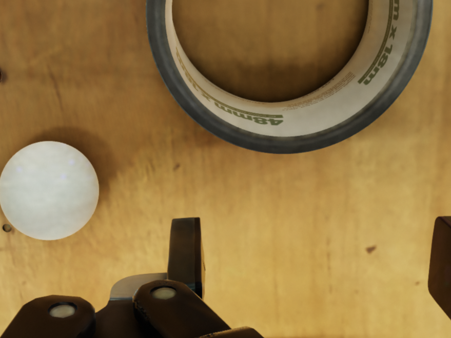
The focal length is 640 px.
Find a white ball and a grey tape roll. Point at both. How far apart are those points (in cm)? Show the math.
White ball: pixel (37, 179), depth ≈ 23.9 cm
Grey tape roll: pixel (394, 23), depth ≈ 21.7 cm
Difference across the image ≈ 13.6 cm
Depth difference = 23.9 − 21.7 = 2.2 cm
Total distance = √(difference across the image² + depth difference²) = √(13.6² + 2.2²) = 13.8 cm
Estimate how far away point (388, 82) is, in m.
0.208
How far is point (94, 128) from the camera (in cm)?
27.0
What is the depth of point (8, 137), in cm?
27.3
